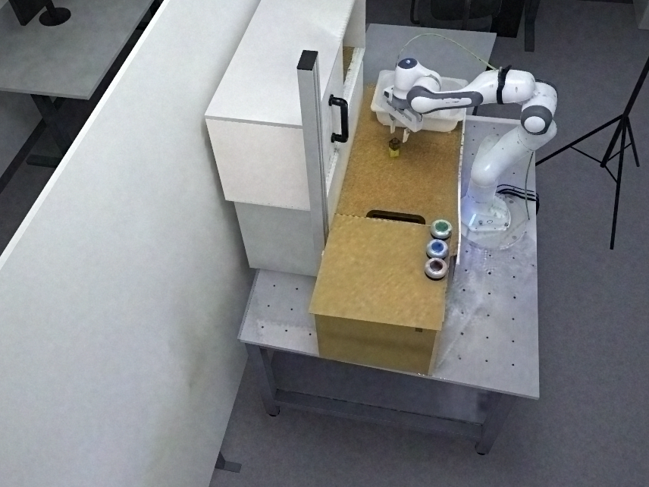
distance camera the wooden drawer located at (415, 219)
Measure in centimetres. No need to be exact. Don't use digits.
Answer:
Two hundred twenty-three centimetres.
Under 300 centimetres from the camera, the spot at (238, 247)? (Y/N)
Answer:
Y.
Where along the depth axis is the spot at (418, 183), counting from the camera in centimetres? No need to be exact. Don't use digits.
Answer:
Two hundred fifty-four centimetres.
Check whether the spot at (170, 441) lies at a greater depth than the spot at (553, 400). (Y/N)
Answer:
N.
